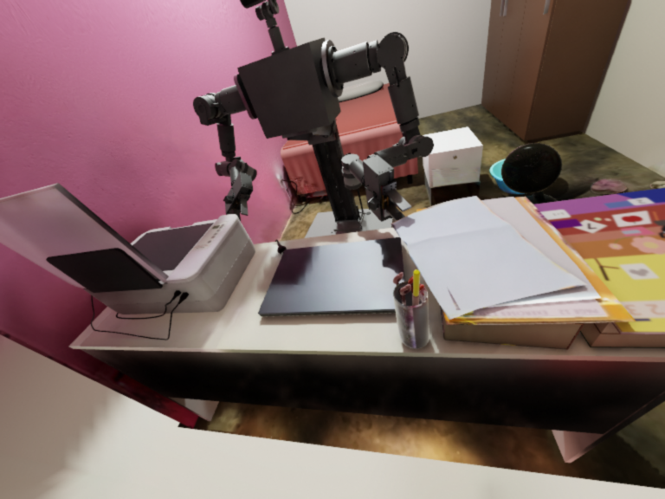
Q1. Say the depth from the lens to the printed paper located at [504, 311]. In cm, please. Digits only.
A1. 36.5

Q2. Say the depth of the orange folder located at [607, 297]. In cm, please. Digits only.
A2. 34.8

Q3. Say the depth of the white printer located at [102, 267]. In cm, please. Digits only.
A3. 60.3

